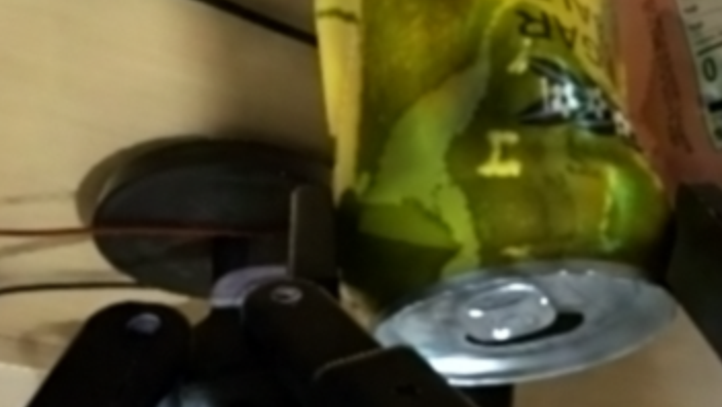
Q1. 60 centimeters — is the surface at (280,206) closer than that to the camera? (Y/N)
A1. Y

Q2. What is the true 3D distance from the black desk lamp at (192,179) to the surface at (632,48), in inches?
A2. 7.8 inches or so.

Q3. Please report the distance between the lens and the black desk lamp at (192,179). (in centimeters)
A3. It's 36.7 centimeters away.

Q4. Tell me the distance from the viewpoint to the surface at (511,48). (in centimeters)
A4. 14.0 centimeters or so.

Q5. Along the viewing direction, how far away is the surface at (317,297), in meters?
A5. Roughly 0.119 meters.

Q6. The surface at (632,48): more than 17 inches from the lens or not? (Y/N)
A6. N

